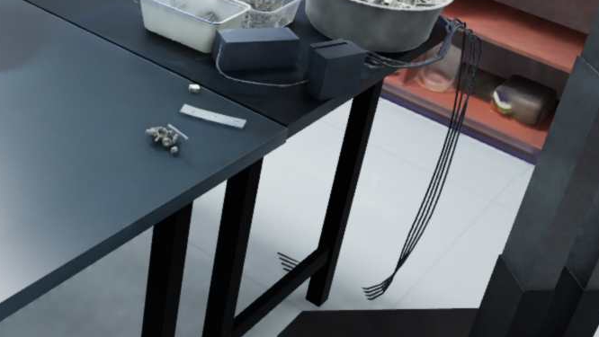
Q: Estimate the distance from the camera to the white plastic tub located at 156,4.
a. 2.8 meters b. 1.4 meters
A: b
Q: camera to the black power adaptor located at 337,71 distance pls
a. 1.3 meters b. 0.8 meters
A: a
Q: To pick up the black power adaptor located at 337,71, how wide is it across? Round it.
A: 0.1 meters
